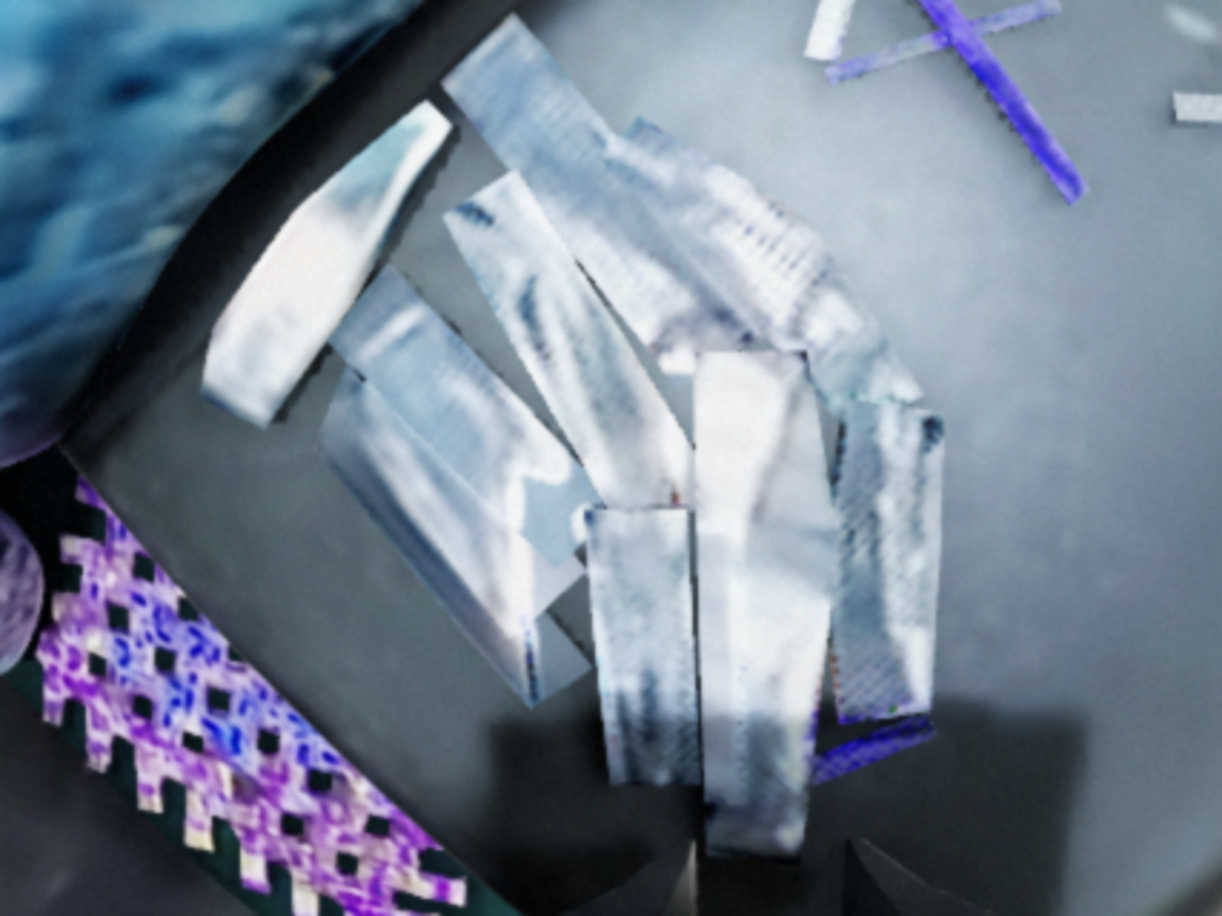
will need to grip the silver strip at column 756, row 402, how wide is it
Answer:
2.1 centimeters
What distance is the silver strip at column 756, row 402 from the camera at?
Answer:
I'd say 13.7 centimeters.
